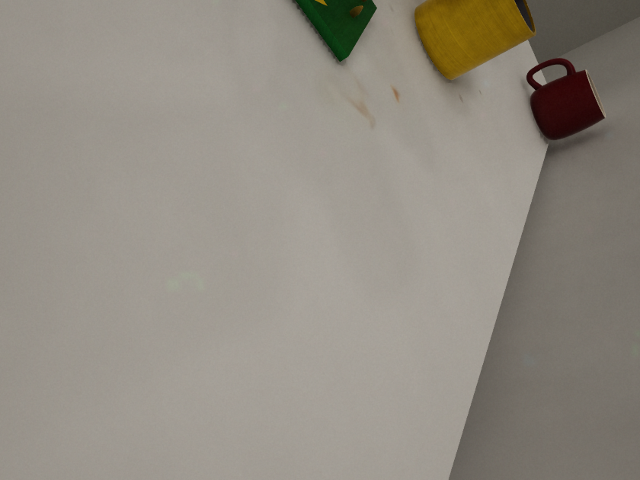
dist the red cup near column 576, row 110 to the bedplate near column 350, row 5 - 50 centimeters
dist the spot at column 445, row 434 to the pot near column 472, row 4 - 33 centimeters
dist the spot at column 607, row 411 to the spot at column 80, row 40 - 28 centimeters
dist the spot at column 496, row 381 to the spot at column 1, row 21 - 30 centimeters
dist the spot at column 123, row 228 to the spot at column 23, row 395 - 5 centimeters
